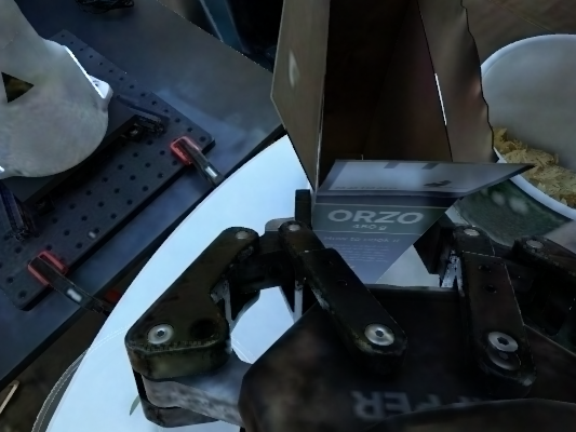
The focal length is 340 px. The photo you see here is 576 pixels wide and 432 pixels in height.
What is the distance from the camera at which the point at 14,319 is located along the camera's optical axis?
37.5cm

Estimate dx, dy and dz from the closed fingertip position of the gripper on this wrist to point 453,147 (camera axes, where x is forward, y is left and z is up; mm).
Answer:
(-58, -20, 17)

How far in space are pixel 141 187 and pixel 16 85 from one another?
16.0 centimetres

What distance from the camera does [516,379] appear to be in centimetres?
6.6

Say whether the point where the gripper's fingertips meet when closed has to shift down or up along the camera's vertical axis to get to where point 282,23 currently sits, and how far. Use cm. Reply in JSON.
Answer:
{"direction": "up", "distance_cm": 4.1}

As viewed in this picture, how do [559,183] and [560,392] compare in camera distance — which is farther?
[559,183]

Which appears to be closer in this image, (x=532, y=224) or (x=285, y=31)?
(x=285, y=31)

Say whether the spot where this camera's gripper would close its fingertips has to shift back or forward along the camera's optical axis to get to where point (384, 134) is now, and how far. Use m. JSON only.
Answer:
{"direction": "forward", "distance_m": 0.027}

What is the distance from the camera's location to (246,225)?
243mm

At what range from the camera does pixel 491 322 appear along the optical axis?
7.9cm

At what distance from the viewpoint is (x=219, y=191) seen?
0.834 ft

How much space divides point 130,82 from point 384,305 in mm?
544

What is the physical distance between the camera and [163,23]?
0.588m

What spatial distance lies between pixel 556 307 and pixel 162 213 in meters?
0.404

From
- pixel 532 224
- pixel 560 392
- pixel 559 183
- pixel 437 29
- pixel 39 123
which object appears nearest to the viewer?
pixel 560 392

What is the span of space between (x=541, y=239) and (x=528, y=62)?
13.9 cm

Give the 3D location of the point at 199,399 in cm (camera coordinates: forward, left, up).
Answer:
(7.7, 2.0, -4.1)

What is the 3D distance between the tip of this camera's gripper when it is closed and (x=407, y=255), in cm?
8.3

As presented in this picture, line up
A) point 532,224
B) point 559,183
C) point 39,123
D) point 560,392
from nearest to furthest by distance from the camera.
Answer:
1. point 560,392
2. point 532,224
3. point 559,183
4. point 39,123

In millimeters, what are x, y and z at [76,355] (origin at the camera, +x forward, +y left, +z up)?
(1176, 739, -488)

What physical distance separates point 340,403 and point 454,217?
166 mm

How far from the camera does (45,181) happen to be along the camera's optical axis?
1.319ft

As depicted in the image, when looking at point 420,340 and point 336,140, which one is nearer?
point 420,340

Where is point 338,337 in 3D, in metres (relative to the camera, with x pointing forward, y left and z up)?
(0.081, -0.012, -0.029)

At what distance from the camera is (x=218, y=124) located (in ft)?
1.620

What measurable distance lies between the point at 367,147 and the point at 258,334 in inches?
5.79

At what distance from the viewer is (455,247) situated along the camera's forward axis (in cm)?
11.4
